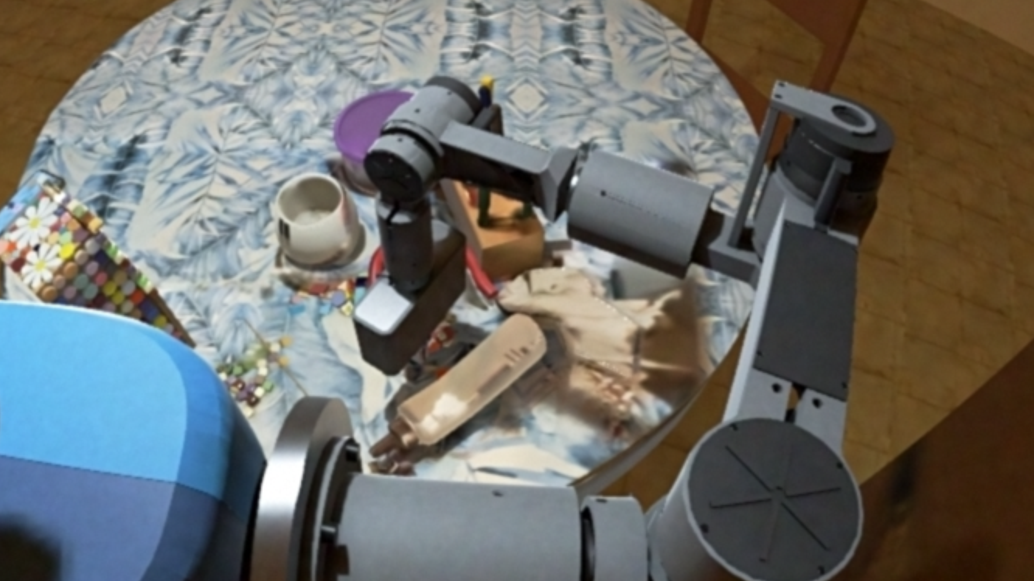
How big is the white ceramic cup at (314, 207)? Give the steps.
Physical size ≈ 12.0 cm
Edge pixels: (311, 172), (321, 266)
Size in the image = sqrt((321 - 311)^2 + (266 - 172)^2) = 95 px
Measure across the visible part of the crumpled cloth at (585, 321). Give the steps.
Physical size ≈ 17.1 cm
Edge pixels: (516, 278), (634, 351)
Size in the image = sqrt((634 - 516)^2 + (351 - 278)^2) = 139 px
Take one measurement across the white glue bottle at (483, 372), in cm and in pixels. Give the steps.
Physical size ≈ 17.9 cm
Edge pixels: (413, 429), (539, 327)
Size in the image = sqrt((539 - 413)^2 + (429 - 327)^2) = 162 px
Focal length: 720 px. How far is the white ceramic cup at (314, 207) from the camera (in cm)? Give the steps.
Depth = focal length * physical size / size in the image = 720 * 12.0 / 95 = 90.9 cm
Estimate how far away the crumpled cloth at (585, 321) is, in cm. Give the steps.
Depth = focal length * physical size / size in the image = 720 * 17.1 / 139 = 88.6 cm
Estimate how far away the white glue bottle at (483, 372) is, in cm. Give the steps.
Depth = focal length * physical size / size in the image = 720 * 17.9 / 162 = 79.6 cm
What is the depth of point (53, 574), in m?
0.252
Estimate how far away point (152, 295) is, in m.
0.734
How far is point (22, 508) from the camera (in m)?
0.266
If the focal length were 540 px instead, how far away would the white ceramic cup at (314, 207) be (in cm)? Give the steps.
Depth = focal length * physical size / size in the image = 540 * 12.0 / 95 = 68.2 cm
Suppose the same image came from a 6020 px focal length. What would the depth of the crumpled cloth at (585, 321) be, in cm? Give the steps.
Depth = focal length * physical size / size in the image = 6020 * 17.1 / 139 = 740.6 cm
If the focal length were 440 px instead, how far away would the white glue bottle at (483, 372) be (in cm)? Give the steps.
Depth = focal length * physical size / size in the image = 440 * 17.9 / 162 = 48.6 cm
